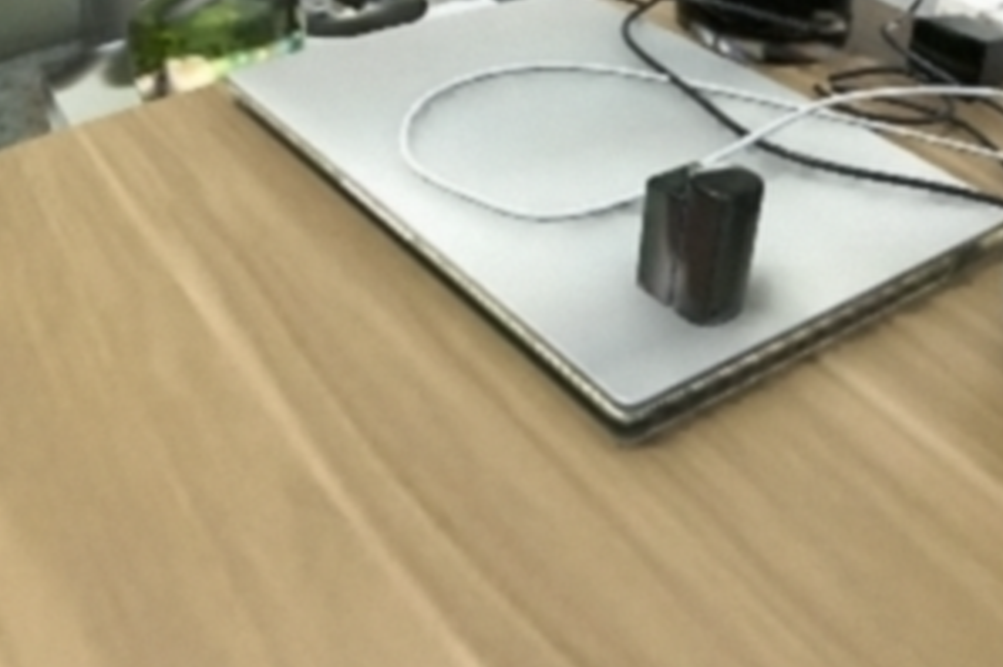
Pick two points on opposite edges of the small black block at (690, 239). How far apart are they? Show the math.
True size ≈ 3.6 cm
Edges: (643, 231), (753, 250)
Size in the image = √((753 - 643)² + (250 - 231)²) = 112 px
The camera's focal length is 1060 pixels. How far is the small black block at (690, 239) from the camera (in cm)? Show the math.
Distance = focal length × true size / size in the image = 1060 × 3.6 / 112 = 34.1 cm
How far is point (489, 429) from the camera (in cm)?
32.8
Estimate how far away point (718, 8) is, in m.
0.540
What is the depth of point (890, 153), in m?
0.433
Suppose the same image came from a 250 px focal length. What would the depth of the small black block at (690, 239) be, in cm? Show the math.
Distance = focal length × true size / size in the image = 250 × 3.6 / 112 = 8.0 cm
